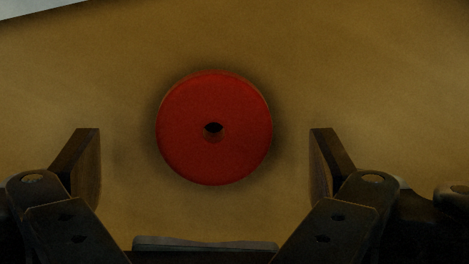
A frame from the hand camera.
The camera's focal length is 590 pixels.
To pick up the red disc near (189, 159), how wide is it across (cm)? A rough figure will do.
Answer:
4
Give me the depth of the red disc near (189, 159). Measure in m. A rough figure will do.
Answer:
0.19
